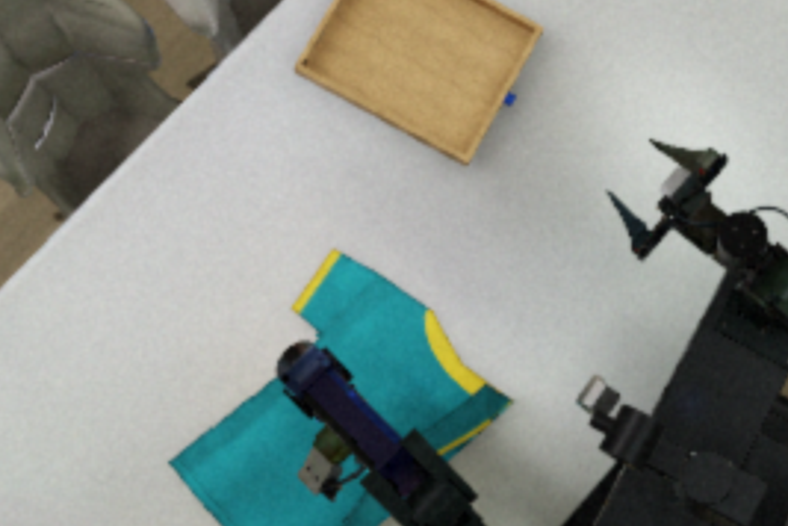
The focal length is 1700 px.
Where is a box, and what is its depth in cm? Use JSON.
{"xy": [435, 84], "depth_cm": 247.6}
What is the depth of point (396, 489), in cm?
192.8
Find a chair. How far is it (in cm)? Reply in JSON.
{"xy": [36, 51], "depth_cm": 247.5}
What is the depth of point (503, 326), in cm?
242.0
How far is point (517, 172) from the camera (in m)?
2.465
